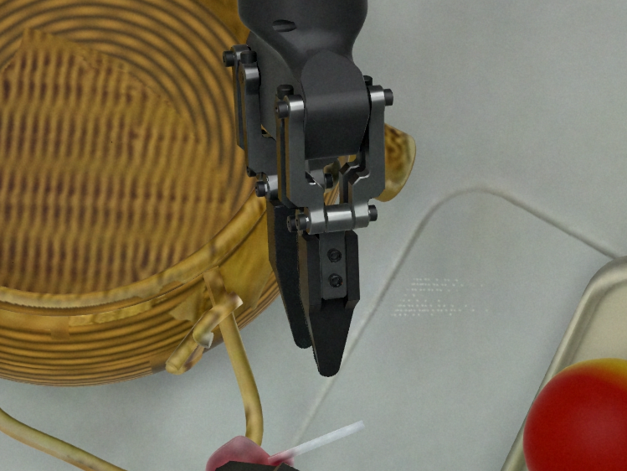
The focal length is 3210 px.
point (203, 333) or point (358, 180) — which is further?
point (203, 333)

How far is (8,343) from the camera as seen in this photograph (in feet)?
4.464

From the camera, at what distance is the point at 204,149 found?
149.0cm

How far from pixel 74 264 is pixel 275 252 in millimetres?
249

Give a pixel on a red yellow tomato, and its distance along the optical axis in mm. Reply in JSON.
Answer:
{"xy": [591, 442], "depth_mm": 1396}

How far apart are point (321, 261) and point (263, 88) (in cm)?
7.5

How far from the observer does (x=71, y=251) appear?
1.482 meters

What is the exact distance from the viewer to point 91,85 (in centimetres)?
149.5

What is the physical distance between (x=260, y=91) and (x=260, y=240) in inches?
5.43

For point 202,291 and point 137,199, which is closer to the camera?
point 202,291

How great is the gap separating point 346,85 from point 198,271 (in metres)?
0.191

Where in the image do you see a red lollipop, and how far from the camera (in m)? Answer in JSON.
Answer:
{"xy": [218, 458], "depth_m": 1.259}

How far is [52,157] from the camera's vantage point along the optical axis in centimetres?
148.9

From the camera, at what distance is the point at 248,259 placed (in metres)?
1.362

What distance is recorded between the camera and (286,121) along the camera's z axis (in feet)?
3.860

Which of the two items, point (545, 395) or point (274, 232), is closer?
point (274, 232)

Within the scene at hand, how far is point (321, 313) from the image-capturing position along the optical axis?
48.03 inches

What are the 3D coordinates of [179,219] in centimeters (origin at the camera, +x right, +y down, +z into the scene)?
(-6.2, -0.7, 148.4)

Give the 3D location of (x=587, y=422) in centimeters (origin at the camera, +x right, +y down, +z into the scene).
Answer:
(11.9, 8.1, 139.8)
